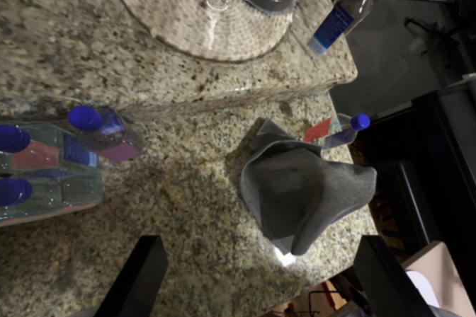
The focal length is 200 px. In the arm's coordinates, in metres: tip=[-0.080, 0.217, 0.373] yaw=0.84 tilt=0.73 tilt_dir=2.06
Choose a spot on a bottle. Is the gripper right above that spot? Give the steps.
Bottle: pixel (105, 141)
Where the gripper would land: (206, 198)
Offset right in the image: about -0.156 m
Offset up in the image: about 0.089 m
Image right, in the arm's axes = (cos(yaw), sin(yaw)) = (cos(0.84), sin(0.84)) = (0.667, 0.745)
Image up, in the arm's axes = (-sin(yaw), cos(yaw)) = (-0.745, 0.667)
Move = offset right * image right + offset up * image up = -0.156 * (0.667, 0.745) + 0.089 * (-0.745, 0.667) = (-0.170, -0.057) m
Goal = tip + move = (-0.080, 0.217) + (-0.170, -0.057) = (-0.250, 0.160) m
Distance to move = sqrt((-0.170)^2 + (-0.057)^2) = 0.179 m
Lined up (within 0.02 m)? 0.179 >= 0.02, so no
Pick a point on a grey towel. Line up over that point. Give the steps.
Grey towel: pixel (297, 214)
Where the gripper would land: (206, 198)
Offset right in the image: about 0.212 m
Offset up in the image: about -0.039 m
Image right, in the arm's axes = (cos(yaw), sin(yaw)) = (cos(0.84), sin(0.84)) = (0.667, 0.745)
Image up, in the arm's axes = (-sin(yaw), cos(yaw)) = (-0.745, 0.667)
Move = offset right * image right + offset up * image up = 0.212 * (0.667, 0.745) + (-0.039) * (-0.745, 0.667) = (0.170, 0.132) m
Goal = tip + move = (-0.080, 0.217) + (0.170, 0.132) = (0.090, 0.349) m
Distance to move = sqrt(0.170^2 + 0.132^2) = 0.215 m
Already lined up (within 0.02 m)? 0.215 >= 0.02, so no
